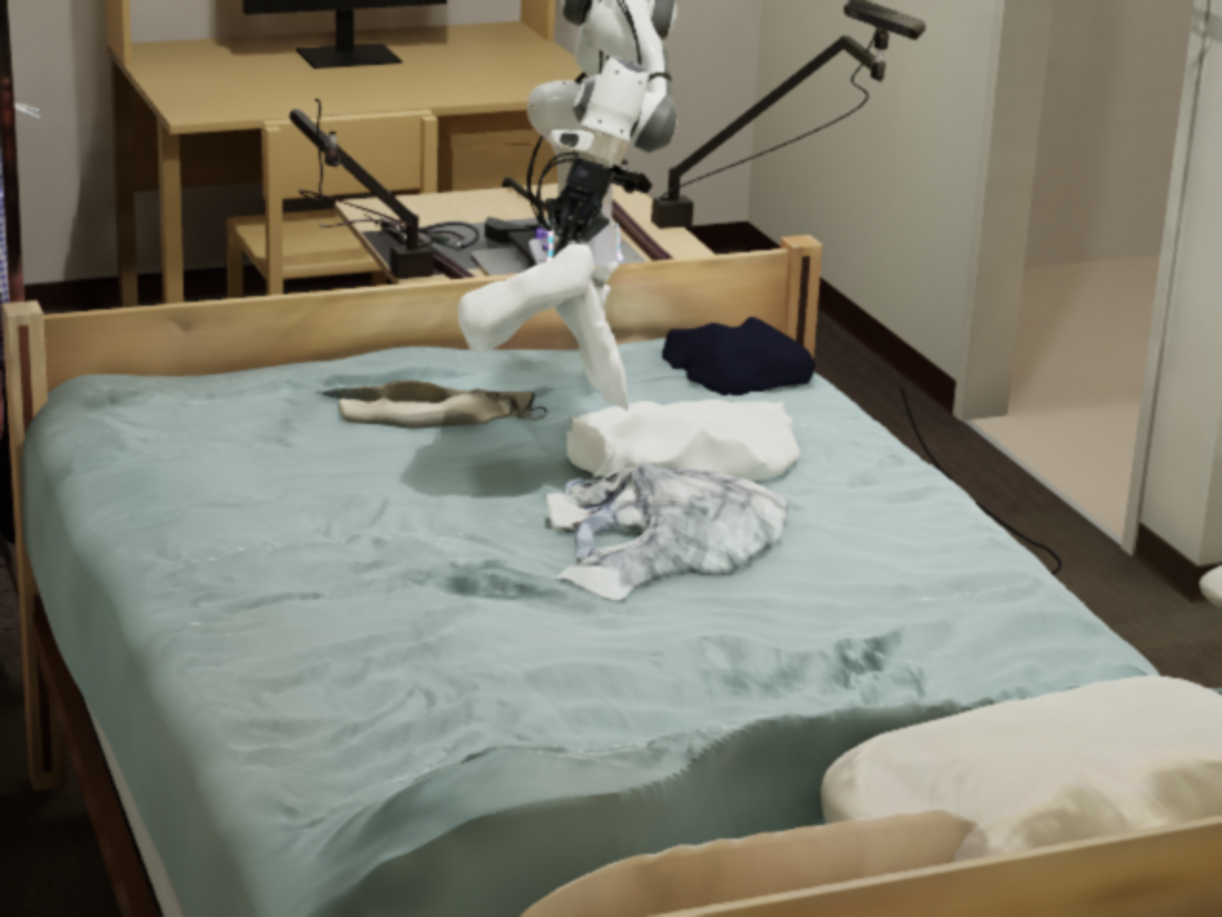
- object length the dark navy clothing near (724, 365) (metres): 0.26
- the dark navy clothing near (724, 365) z-depth (metres): 4.87
